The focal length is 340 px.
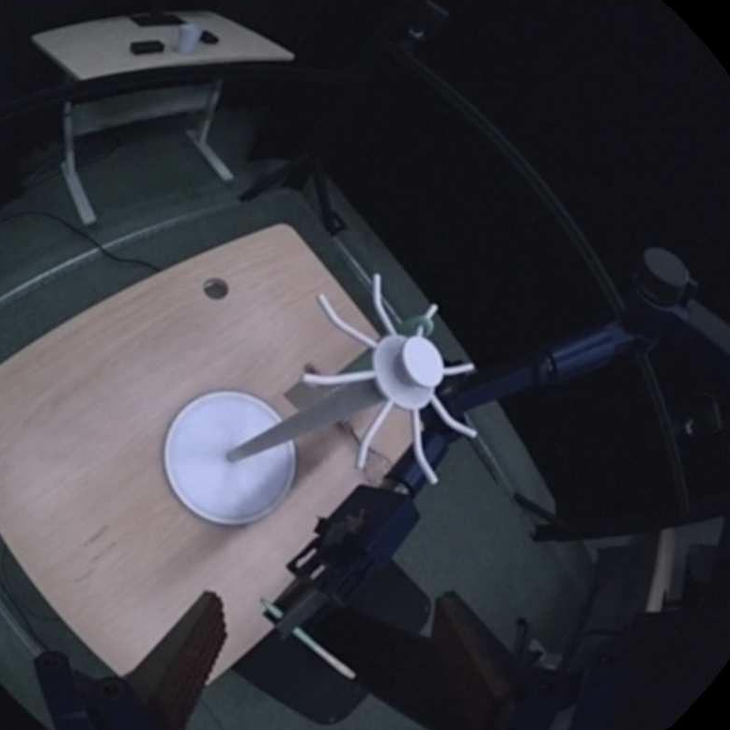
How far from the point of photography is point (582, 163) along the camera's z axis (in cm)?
102.6

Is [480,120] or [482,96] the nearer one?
[480,120]

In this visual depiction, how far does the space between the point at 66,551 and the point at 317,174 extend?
64.91 inches

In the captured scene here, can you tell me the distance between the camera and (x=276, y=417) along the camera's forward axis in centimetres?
54.2

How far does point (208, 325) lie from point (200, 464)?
239 mm

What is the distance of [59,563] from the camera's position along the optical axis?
0.920 feet

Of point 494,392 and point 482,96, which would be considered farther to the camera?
point 482,96

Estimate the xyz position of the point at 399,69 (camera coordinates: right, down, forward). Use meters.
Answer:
(0.215, -1.426, 1.224)

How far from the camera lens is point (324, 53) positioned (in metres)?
1.100

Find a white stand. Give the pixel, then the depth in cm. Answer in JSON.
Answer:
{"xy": [210, 467], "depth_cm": 45.8}

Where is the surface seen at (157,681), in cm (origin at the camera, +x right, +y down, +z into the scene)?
(-4.6, 7.5, 4.4)

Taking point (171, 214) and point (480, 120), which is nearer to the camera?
point (480, 120)

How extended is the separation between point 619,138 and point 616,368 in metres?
1.025

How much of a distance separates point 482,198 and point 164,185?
146.4cm

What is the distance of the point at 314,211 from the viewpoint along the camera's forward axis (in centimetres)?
160.4

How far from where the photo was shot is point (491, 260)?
152.2 centimetres

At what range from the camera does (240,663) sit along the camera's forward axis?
0.510 metres

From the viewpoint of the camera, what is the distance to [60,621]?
507mm
